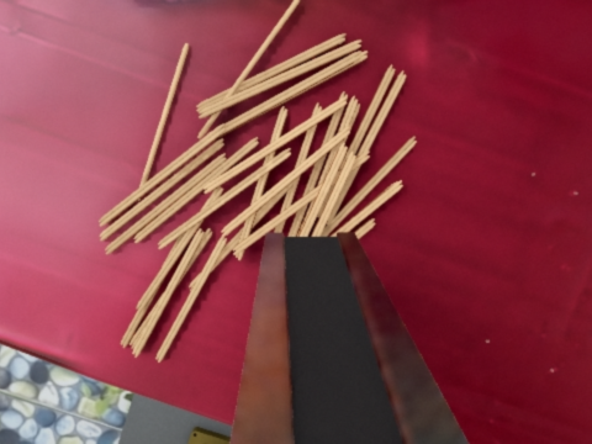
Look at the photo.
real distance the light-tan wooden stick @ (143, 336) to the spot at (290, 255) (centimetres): 7.9
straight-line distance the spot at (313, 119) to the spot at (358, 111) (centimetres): 1.7
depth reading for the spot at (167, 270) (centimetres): 12.0
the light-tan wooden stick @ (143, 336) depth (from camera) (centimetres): 12.2
